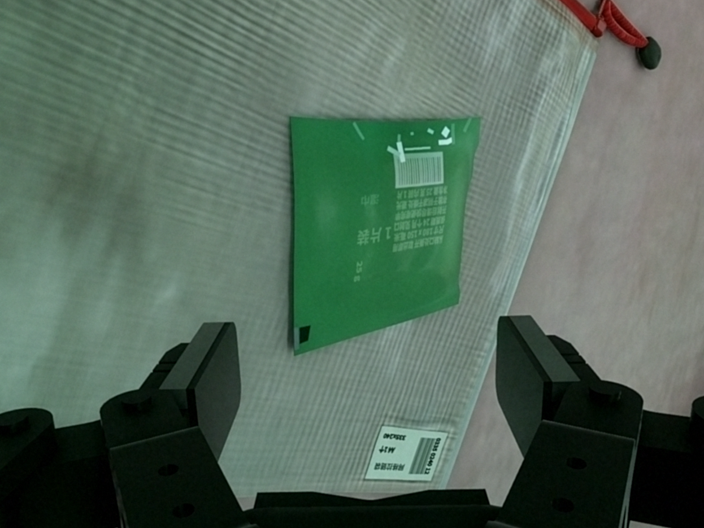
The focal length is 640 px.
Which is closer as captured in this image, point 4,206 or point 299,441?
point 4,206

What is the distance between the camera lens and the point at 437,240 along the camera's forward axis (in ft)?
0.865

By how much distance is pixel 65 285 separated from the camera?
18.3 cm

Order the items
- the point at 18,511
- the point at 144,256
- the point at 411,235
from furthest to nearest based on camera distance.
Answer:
the point at 411,235 → the point at 144,256 → the point at 18,511

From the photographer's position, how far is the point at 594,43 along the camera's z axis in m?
0.302

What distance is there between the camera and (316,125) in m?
0.217

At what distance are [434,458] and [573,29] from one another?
209mm

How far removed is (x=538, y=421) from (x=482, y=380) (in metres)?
0.198

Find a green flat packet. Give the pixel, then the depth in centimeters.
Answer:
(347, 227), 23.1 centimeters

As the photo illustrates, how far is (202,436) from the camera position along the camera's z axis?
8.8 centimetres

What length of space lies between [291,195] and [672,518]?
0.502ft

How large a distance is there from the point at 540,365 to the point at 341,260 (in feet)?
0.399

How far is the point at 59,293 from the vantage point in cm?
18.2

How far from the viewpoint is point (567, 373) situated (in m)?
0.117

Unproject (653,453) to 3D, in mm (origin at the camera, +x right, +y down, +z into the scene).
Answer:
(47, 30, 100)

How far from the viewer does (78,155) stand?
17.3 cm

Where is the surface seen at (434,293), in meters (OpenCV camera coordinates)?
(0.036, 0.013, 0.277)

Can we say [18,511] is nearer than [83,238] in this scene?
Yes
